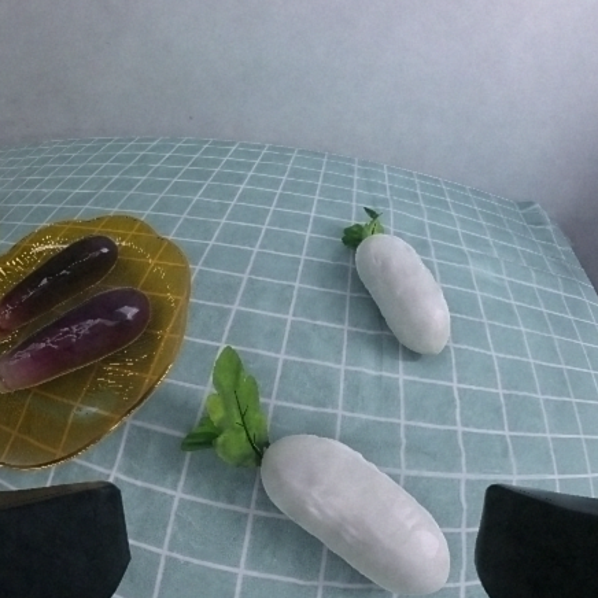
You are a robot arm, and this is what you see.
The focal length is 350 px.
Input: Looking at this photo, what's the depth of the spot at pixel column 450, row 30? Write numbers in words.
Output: three hundred fifty-six millimetres
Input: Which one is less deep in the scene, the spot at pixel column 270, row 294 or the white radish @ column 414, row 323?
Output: the white radish @ column 414, row 323
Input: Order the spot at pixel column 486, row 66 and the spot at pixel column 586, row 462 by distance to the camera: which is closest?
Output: the spot at pixel column 586, row 462
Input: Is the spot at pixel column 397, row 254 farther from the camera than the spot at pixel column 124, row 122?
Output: no
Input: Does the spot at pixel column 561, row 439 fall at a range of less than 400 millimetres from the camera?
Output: yes
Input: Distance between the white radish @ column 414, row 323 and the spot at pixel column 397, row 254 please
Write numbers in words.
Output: sixty-two millimetres
